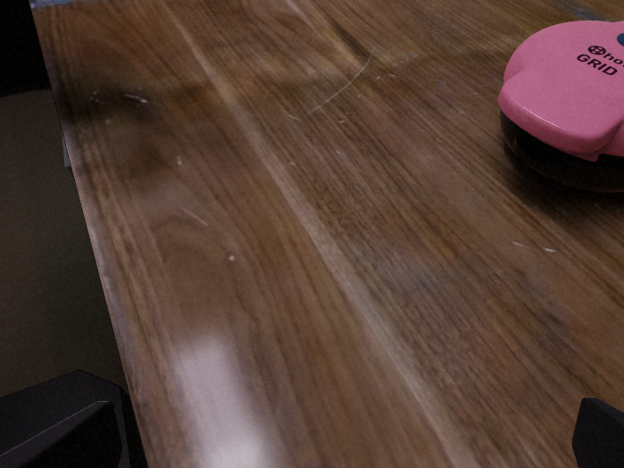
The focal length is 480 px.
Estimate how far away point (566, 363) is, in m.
0.230
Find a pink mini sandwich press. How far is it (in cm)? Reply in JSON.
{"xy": [575, 112], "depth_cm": 25.4}
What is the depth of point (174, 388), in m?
0.217
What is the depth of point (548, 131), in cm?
25.2
